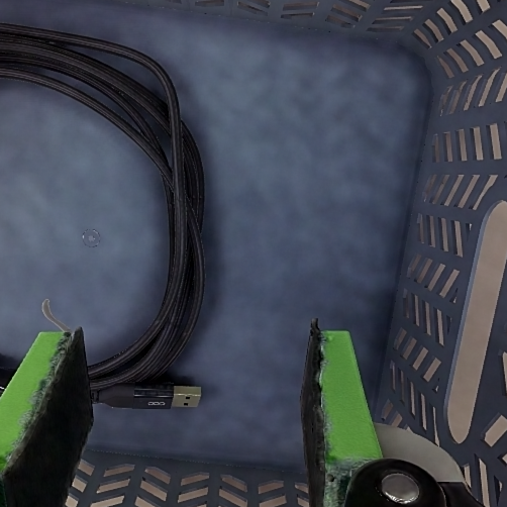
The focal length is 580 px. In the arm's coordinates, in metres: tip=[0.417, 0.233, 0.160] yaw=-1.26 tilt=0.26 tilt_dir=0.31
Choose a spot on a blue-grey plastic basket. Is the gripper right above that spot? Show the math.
Blue-grey plastic basket: pixel (359, 117)
Spot straight below the gripper: (221, 260)
Gap right in the picture ≈ 0.061 m
Gap up in the picture ≈ 0.065 m
Picture right, in the arm's axes = (cos(yaw), sin(yaw)) = (cos(-1.26), sin(-1.26)) = (0.306, -0.952)
Picture up, in the arm's axes = (-sin(yaw), cos(yaw)) = (0.952, 0.306)
Move = gap right × picture right + gap up × picture up = 0.061 × (0.306, -0.952) + 0.065 × (0.952, 0.306) = (0.081, -0.038) m
Goal = tip + move = (0.417, 0.233) + (0.081, -0.038) = (0.498, 0.195) m
Distance to move = √(0.081² + (-0.038)²) = 0.089 m
Lined up (within 0.02 m)? 0.089 ≥ 0.02, so no
